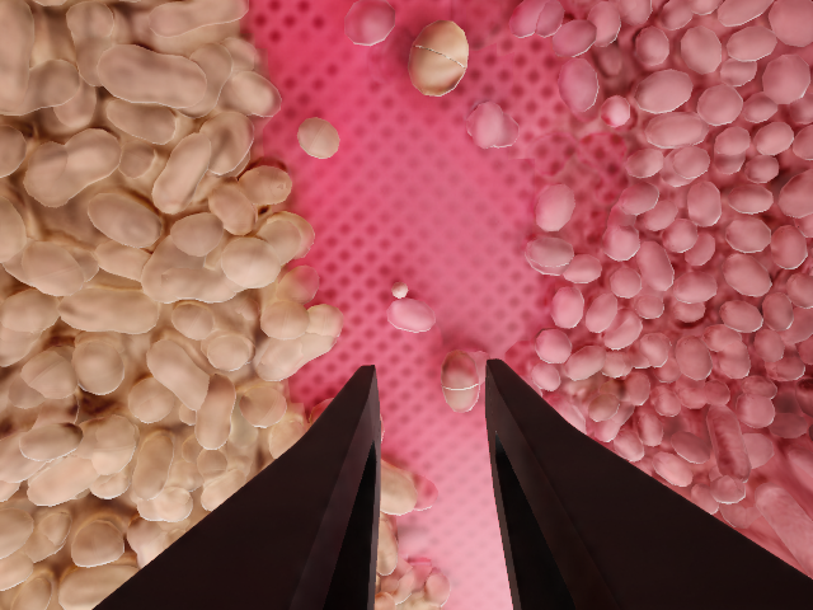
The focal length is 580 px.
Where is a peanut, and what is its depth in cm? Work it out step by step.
Location: (459, 361)
Opposite edges: (459, 350), (459, 388)
Size in the image = 388 - 350 = 38 px
Actual size ≈ 1.2 cm
Distance = focal length × actual size / size in the image = 580 × 1.2 / 38 = 18.3 cm
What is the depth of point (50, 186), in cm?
14.4
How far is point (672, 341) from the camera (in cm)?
18.2
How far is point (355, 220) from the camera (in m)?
0.181
